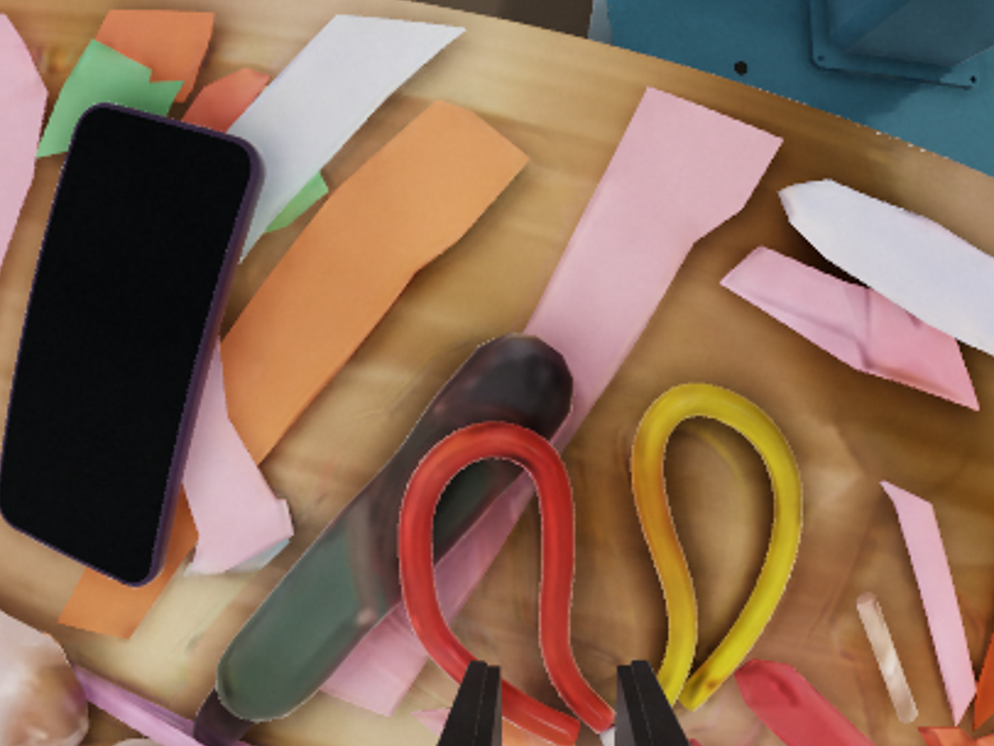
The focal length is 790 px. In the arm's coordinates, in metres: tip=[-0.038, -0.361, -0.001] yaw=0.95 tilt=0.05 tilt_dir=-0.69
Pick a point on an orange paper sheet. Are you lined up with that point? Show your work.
Orange paper sheet: pixel (417, 226)
Spot straight below the gripper: (555, 622)
Gap right in the image ≈ -0.039 m
Gap up in the image ≈ 0.112 m
Image right, in the arm's axes = (cos(yaw), sin(yaw)) = (cos(0.95), sin(0.95)) = (0.582, 0.813)
Image up, in the arm's axes = (-sin(yaw), cos(yaw)) = (-0.813, 0.582)
Move = gap right × image right + gap up × image up = -0.039 × (0.582, 0.813) + 0.112 × (-0.813, 0.582) = (-0.114, 0.033) m
New position = tip + move = (-0.038, -0.361) + (-0.114, 0.033) = (-0.152, -0.328) m
Distance to move = √((-0.114)² + 0.033²) = 0.119 m
Lined up (within 0.02 m)? 0.119 ≥ 0.02, so no
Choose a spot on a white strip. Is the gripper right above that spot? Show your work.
White strip: pixel (978, 306)
Spot straight below the gripper: (555, 622)
Gap right in the image ≈ 0.134 m
Gap up in the image ≈ 0.091 m
Image right, in the arm's axes = (cos(yaw), sin(yaw)) = (cos(0.95), sin(0.95)) = (0.582, 0.813)
Image up, in the arm's axes = (-sin(yaw), cos(yaw)) = (-0.813, 0.582)
Move = gap right × image right + gap up × image up = 0.134 × (0.582, 0.813) + 0.091 × (-0.813, 0.582) = (0.004, 0.162) m
New position = tip + move = (-0.038, -0.361) + (0.004, 0.162) = (-0.034, -0.199) m
Distance to move = √(0.004² + 0.162²) = 0.162 m
Lined up (within 0.02 m)? 0.162 ≥ 0.02, so no
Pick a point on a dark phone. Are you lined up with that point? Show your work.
Dark phone: pixel (135, 258)
Spot straight below the gripper: (555, 622)
Gap right in the image ≈ -0.126 m
Gap up in the image ≈ 0.106 m
Image right, in the arm's axes = (cos(yaw), sin(yaw)) = (cos(0.95), sin(0.95)) = (0.582, 0.813)
Image up, in the arm's axes = (-sin(yaw), cos(yaw)) = (-0.813, 0.582)
Move = gap right × image right + gap up × image up = -0.126 × (0.582, 0.813) + 0.106 × (-0.813, 0.582) = (-0.160, -0.041) m
New position = tip + move = (-0.038, -0.361) + (-0.160, -0.041) = (-0.198, -0.402) m
Distance to move = √((-0.160)² + (-0.041)²) = 0.165 m
Lined up (within 0.02 m)? 0.165 ≥ 0.02, so no
